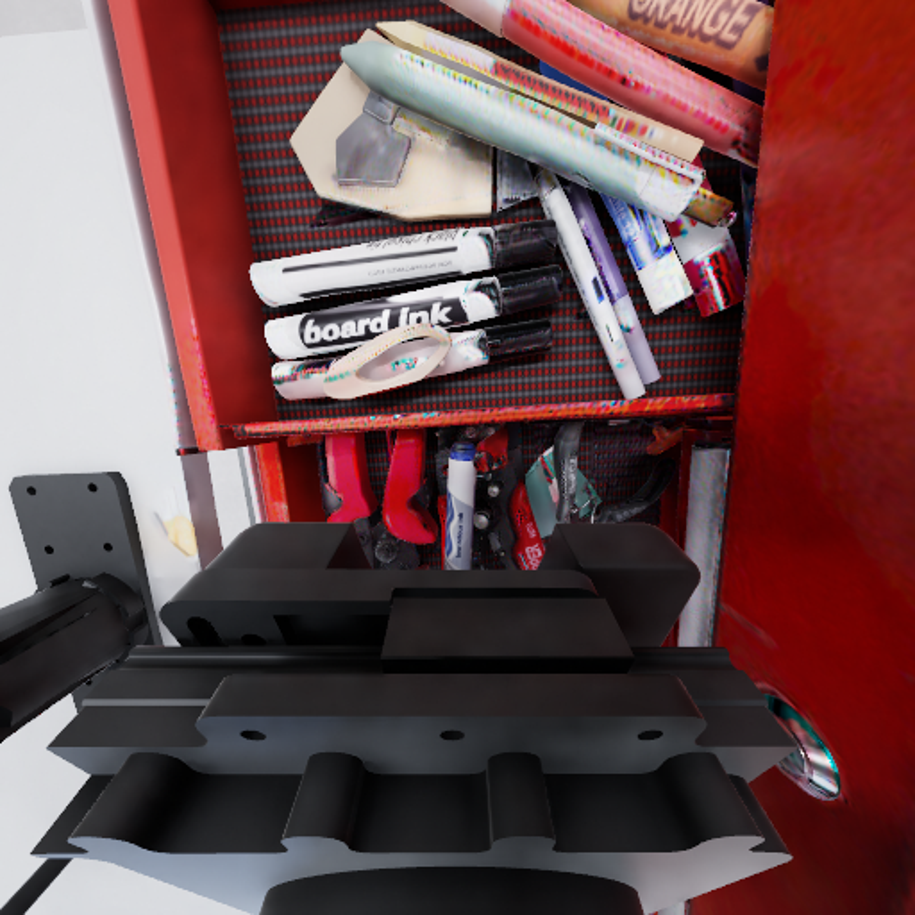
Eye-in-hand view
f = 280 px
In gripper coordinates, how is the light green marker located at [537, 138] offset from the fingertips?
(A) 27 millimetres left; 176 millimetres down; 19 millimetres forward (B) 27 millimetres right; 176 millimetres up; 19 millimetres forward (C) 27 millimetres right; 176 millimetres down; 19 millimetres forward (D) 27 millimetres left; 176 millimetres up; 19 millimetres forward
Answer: (B)
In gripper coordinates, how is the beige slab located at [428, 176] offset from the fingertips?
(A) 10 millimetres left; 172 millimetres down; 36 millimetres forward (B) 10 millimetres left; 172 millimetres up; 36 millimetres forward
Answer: (B)
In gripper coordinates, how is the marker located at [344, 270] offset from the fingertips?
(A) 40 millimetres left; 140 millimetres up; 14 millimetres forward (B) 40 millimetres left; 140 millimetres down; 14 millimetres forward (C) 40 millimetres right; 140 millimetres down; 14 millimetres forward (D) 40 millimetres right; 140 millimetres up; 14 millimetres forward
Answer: (A)
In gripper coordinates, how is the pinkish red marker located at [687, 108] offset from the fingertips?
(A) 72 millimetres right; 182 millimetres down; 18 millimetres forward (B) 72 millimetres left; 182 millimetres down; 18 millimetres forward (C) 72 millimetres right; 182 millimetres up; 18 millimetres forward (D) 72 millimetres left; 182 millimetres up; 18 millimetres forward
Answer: (C)
